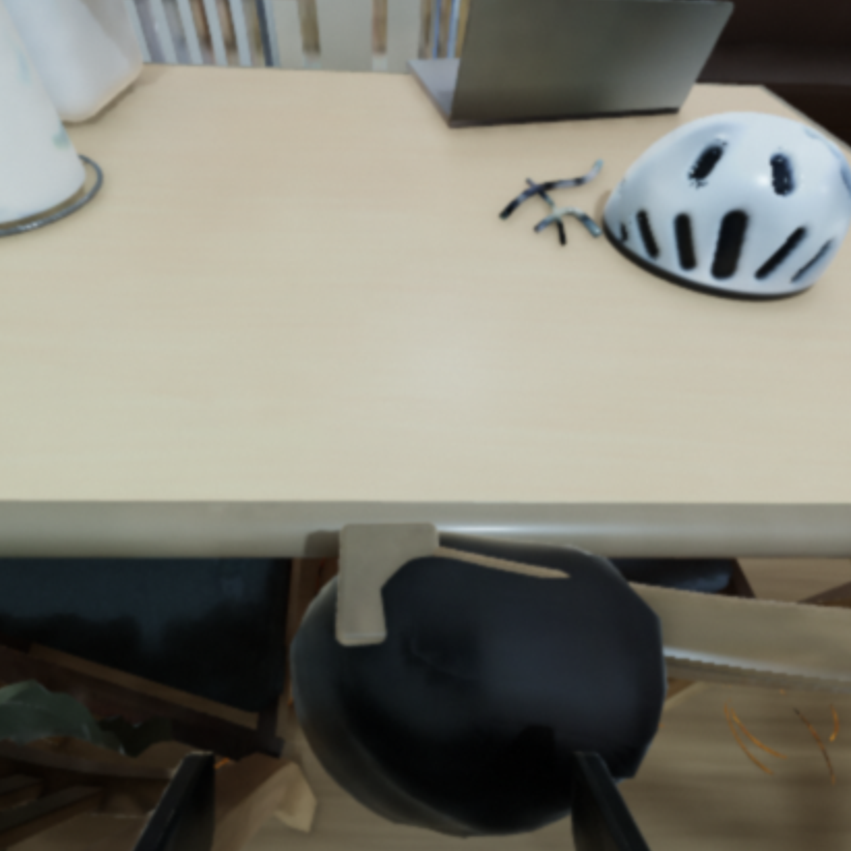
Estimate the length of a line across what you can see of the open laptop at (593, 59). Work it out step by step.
Actual size ~ 38.2 cm
Endpoints: (436, 59), (708, 59)
Size in the image = 708 - 436 = 272 px
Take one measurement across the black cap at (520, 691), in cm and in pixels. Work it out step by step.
Actual size ~ 12.9 cm
Endpoints: (290, 665), (662, 708)
Size in the image = sqrt((662 - 290)**2 + (708 - 665)**2) = 374 px
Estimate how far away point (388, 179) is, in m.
0.52
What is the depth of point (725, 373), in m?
0.34
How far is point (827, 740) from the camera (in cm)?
82.1
